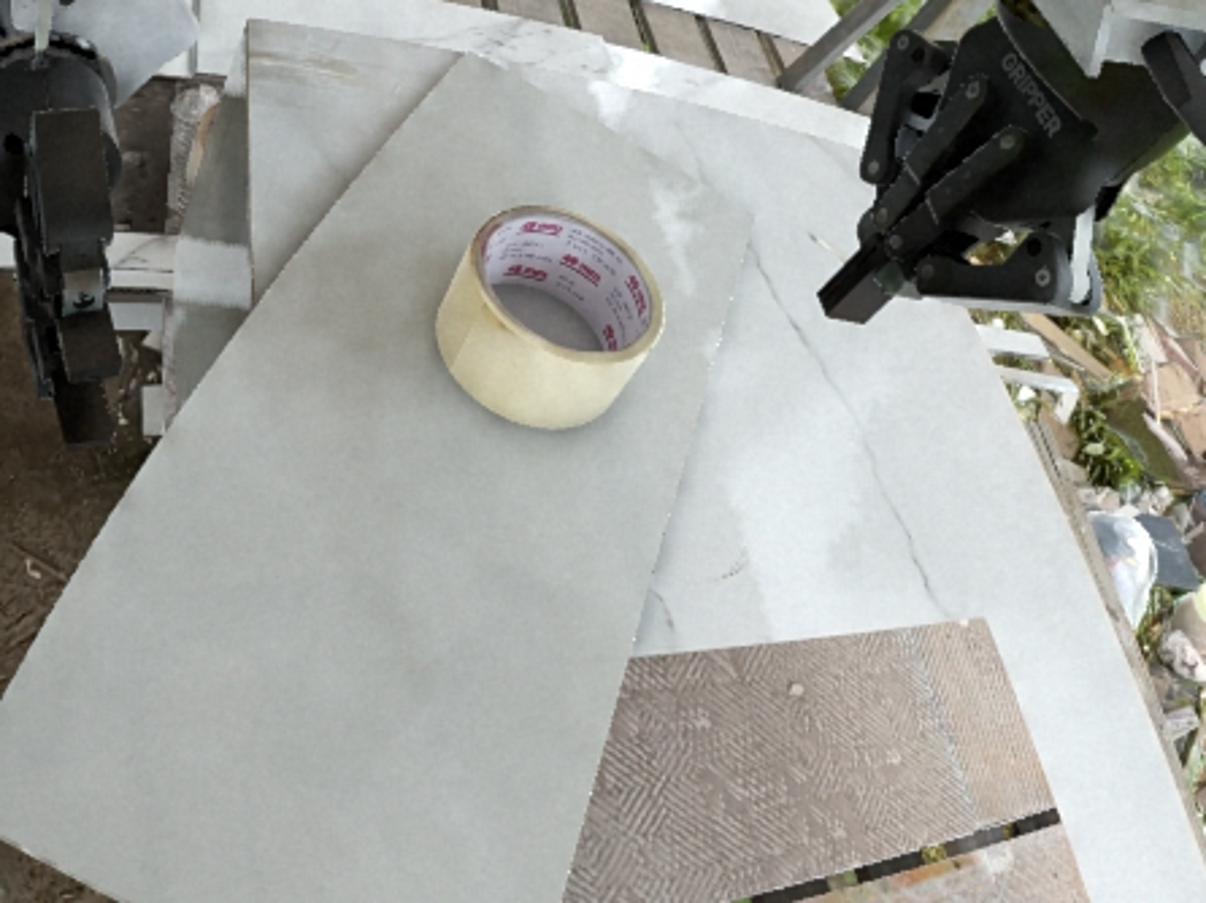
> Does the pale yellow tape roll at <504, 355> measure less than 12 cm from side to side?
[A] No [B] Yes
B
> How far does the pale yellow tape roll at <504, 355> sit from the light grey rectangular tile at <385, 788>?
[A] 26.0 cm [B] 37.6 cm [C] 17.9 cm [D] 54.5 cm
C
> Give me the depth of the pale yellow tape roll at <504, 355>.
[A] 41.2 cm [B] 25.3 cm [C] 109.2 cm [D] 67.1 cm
A
